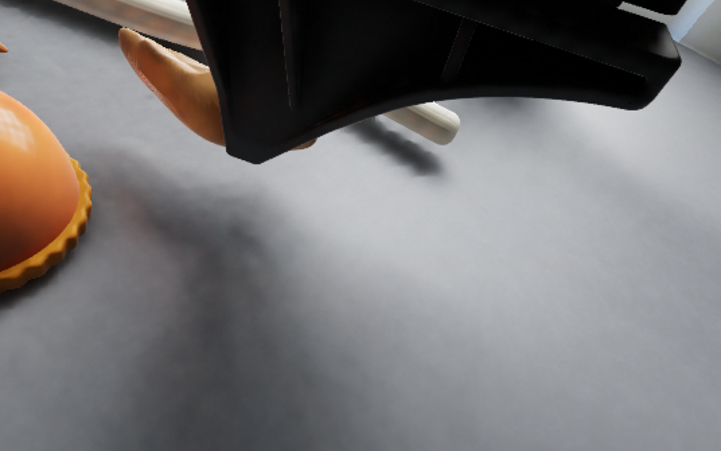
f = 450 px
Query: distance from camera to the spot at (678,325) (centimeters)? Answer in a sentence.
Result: The camera is 18.7 centimetres from the spot at (678,325).
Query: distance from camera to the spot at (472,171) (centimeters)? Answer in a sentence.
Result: The camera is 22.1 centimetres from the spot at (472,171).
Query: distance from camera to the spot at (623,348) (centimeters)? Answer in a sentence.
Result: The camera is 17.3 centimetres from the spot at (623,348).
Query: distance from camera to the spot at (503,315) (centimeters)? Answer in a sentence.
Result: The camera is 17.1 centimetres from the spot at (503,315).
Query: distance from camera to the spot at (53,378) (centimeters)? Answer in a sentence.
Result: The camera is 12.5 centimetres from the spot at (53,378).
